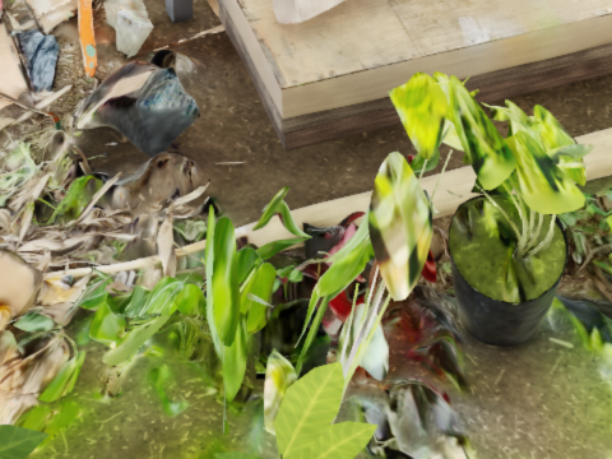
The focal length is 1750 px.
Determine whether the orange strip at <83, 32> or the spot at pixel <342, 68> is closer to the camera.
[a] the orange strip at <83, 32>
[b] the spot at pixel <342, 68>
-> b
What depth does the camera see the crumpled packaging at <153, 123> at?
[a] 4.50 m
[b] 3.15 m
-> b
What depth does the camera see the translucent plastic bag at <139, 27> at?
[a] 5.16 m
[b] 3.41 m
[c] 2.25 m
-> b
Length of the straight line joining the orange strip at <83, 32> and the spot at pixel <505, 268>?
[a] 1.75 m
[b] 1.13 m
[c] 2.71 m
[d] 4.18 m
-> b
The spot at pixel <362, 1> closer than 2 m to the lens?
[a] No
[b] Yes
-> a
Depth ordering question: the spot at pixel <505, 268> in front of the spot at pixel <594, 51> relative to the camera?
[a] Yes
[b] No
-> a
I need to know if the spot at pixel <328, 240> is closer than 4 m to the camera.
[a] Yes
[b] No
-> a
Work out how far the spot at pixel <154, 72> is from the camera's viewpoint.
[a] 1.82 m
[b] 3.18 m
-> b
